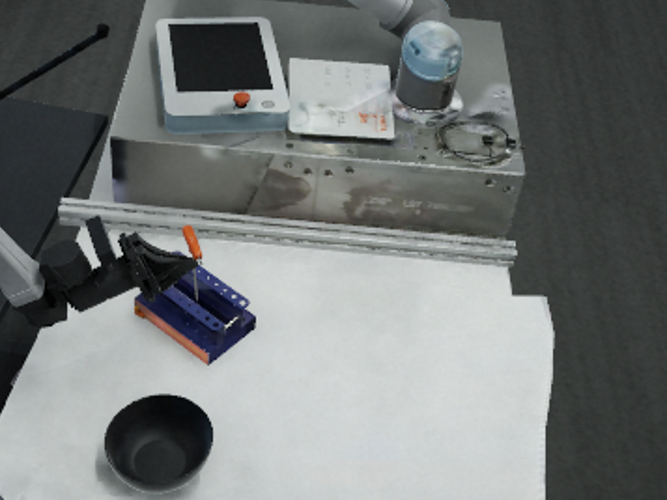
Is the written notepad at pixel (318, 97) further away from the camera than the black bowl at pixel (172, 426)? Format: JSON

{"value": true}

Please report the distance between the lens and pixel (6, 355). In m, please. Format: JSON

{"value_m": 2.72}

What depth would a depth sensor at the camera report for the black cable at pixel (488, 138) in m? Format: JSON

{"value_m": 2.09}

